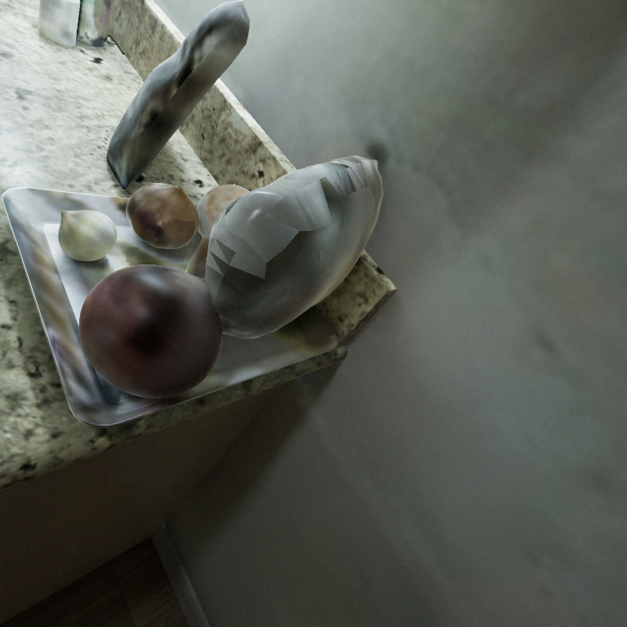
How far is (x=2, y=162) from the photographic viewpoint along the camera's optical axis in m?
0.403

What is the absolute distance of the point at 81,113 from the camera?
1.718 ft

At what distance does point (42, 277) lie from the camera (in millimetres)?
318

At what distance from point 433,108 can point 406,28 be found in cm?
8.2

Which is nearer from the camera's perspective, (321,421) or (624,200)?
(624,200)

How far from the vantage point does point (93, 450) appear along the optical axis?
0.285 m

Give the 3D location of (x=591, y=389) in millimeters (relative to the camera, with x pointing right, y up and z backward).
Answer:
(225, -61, -321)

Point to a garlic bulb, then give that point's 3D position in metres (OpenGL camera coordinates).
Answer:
[91,237], at (-0.191, 0.066, -0.341)

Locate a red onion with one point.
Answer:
[129, 331]

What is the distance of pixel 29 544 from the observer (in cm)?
50.5

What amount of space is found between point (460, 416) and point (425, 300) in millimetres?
123

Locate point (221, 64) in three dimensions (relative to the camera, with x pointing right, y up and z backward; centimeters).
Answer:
(-8.9, 24.2, -38.4)

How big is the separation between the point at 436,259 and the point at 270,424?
0.379 m

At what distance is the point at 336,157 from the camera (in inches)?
17.82

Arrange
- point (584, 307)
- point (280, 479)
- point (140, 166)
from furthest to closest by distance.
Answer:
point (280, 479) > point (140, 166) > point (584, 307)

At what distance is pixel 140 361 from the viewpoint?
0.251 meters

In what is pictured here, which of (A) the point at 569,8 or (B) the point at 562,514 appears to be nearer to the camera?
(A) the point at 569,8

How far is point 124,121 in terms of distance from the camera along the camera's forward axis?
1.547 ft

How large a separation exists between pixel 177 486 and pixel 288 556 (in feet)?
0.802

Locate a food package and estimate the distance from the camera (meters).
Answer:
[259,266], 0.248 meters
